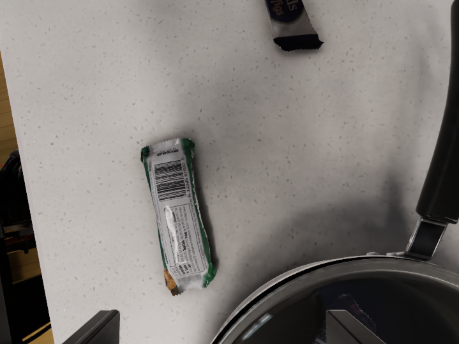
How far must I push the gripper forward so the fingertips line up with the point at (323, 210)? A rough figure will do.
Roughly 14 cm.

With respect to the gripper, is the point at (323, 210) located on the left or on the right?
Should be right.

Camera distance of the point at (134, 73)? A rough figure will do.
I'd say 27 cm.

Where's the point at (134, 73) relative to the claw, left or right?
Easy: left.

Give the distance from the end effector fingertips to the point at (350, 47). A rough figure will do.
28 cm from the fingertips.

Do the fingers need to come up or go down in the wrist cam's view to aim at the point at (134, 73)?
It has to go up to point at the point at (134, 73).

